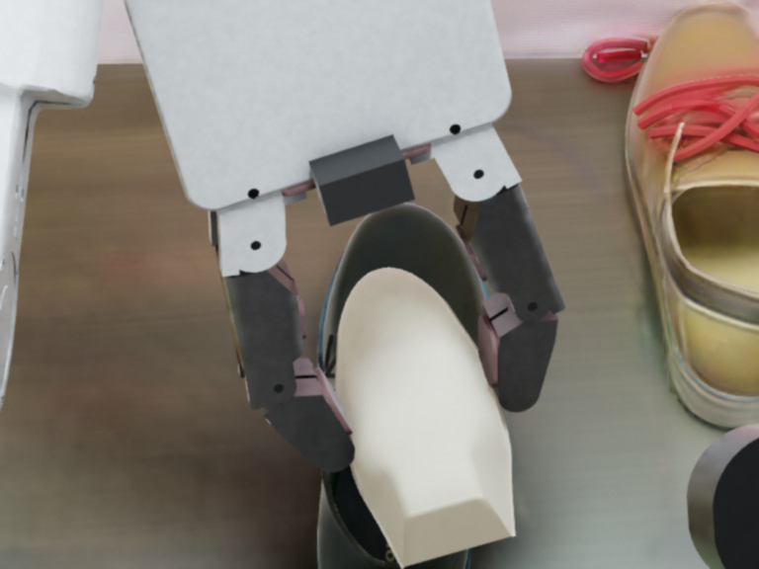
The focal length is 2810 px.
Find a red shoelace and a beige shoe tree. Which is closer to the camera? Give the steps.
Red shoelace: pixel (691, 84), depth: about 154.4 cm
Beige shoe tree: pixel (410, 461), depth: about 132.6 cm
Compare the depths: 132.6 < 154.4
Answer: beige shoe tree
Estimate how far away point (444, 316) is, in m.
1.377
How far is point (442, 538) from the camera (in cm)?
134.2
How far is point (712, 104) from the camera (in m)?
1.523
